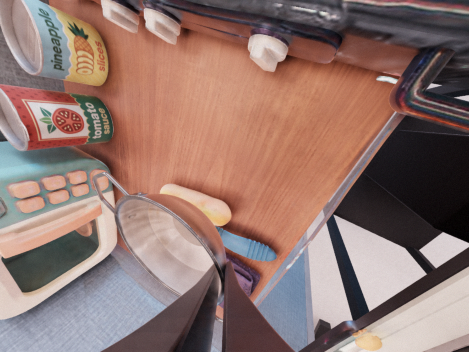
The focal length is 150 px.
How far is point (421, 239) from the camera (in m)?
0.567
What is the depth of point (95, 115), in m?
0.194
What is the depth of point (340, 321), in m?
1.035
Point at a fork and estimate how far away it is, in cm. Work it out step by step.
Position in the image: (234, 240)
Edge pixels: (240, 255), (247, 238)
Apparent size = sqrt((247 - 240)^2 + (255 - 238)^2) = 18 px
Real size ≈ 2.1 cm
Distance = focal length * real size / apparent size = 150 * 2.1 / 18 = 17.5 cm
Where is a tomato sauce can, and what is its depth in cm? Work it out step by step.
Position in the image: (70, 112)
Edge pixels: (51, 147), (58, 91)
Apparent size = sqrt((58 - 51)^2 + (147 - 91)^2) = 56 px
Real size ≈ 6.7 cm
Distance = focal length * real size / apparent size = 150 * 6.7 / 56 = 17.9 cm
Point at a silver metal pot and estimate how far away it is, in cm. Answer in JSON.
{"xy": [154, 230], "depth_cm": 13.8}
